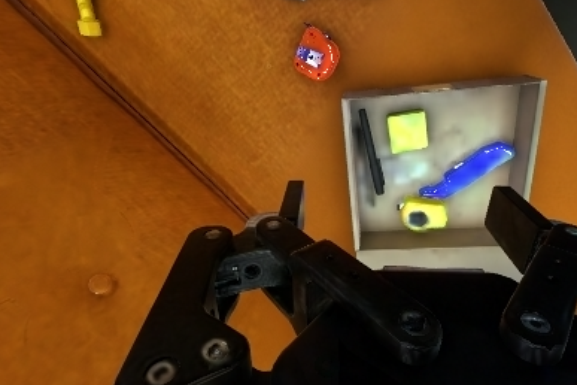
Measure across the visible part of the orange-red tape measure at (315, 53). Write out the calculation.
True span ~ 5.7 cm
Opposite edges: (305, 74), (326, 33)
Apparent span = sqrt((326 - 305)**2 + (74 - 33)**2) = 46 px
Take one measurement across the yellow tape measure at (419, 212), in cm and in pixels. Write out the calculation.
True span ~ 6.7 cm
Opposite edges: (401, 212), (445, 212)
Apparent span = 445 - 401 = 44 px
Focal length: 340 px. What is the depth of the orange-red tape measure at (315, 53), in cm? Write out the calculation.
Depth = focal length * true span / apparent span = 340 * 5.7 / 46 = 42.1 cm
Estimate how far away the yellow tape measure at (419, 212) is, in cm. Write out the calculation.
Depth = focal length * true span / apparent span = 340 * 6.7 / 44 = 51.8 cm
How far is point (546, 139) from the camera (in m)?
0.485
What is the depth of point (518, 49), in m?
0.443
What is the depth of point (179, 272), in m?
0.089
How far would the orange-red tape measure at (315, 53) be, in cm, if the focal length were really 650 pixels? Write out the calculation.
Depth = focal length * true span / apparent span = 650 * 5.7 / 46 = 80.5 cm
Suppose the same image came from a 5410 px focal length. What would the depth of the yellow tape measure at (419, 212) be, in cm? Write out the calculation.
Depth = focal length * true span / apparent span = 5410 * 6.7 / 44 = 823.8 cm
